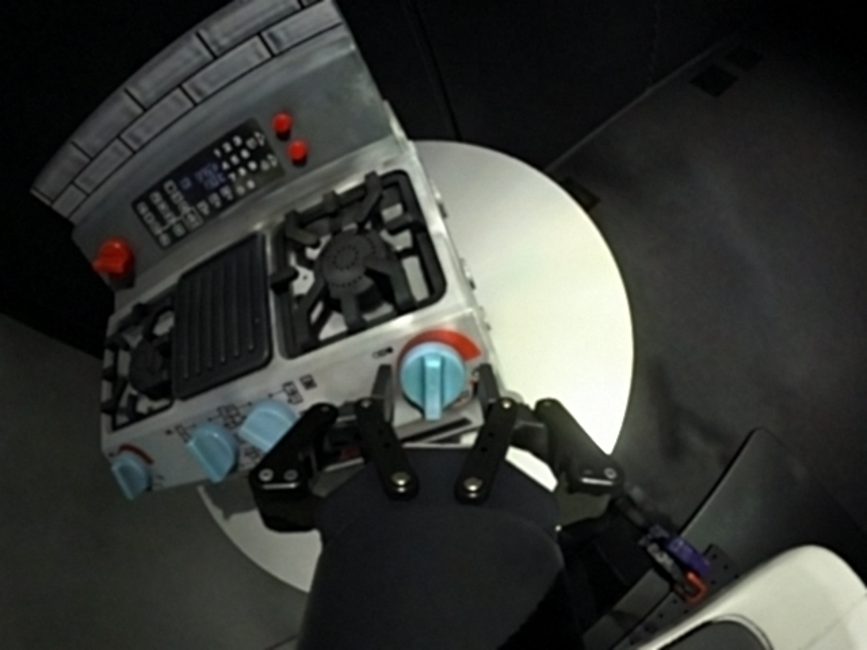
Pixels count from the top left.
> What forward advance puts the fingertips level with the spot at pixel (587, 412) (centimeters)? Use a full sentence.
The spot at pixel (587, 412) lies ahead of the gripper tips, along the gripper axis, by 25.0cm.
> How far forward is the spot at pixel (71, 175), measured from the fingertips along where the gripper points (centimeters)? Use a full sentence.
In the gripper's forward direction, the gap from the tips to the spot at pixel (71, 175) measures 8.8cm.
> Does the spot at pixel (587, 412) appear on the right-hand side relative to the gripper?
Yes.
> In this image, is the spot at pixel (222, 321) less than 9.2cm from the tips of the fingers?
No.
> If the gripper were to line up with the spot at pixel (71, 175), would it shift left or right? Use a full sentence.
With respect to the fingers, the spot at pixel (71, 175) is located on the left.
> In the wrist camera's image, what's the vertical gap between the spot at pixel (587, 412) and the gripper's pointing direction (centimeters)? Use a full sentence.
The TCP, moving up or down in the tool frame to center on the spot at pixel (587, 412), needs to go 19.8cm down.
